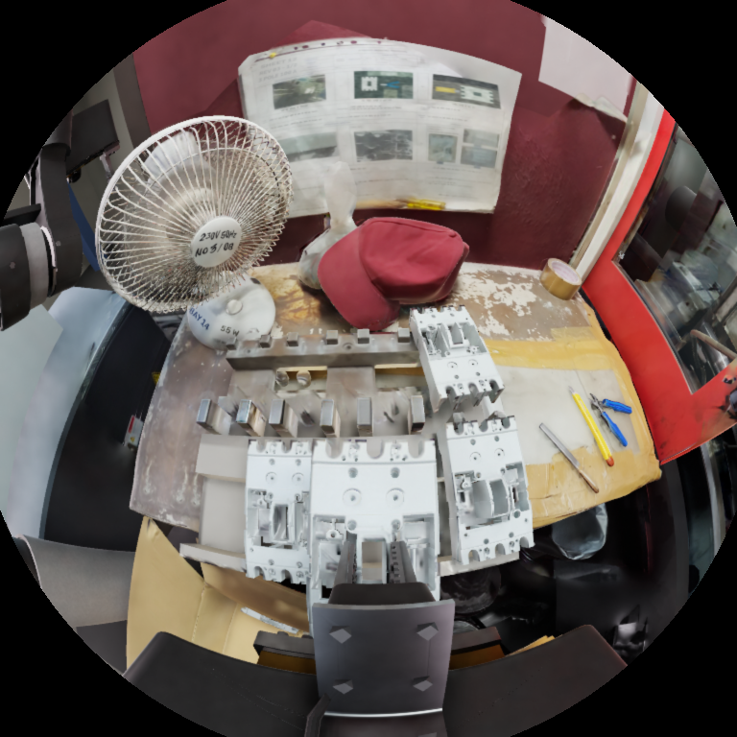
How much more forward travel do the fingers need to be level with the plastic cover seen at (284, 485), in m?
around 0.097 m
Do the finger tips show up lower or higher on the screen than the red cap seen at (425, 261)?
lower
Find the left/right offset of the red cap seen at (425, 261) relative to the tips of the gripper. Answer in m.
right by 0.085 m
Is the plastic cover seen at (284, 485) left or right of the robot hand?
left
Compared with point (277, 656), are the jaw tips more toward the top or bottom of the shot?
top
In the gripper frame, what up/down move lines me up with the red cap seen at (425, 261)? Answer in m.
up by 0.252 m
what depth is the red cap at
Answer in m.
around 0.389 m
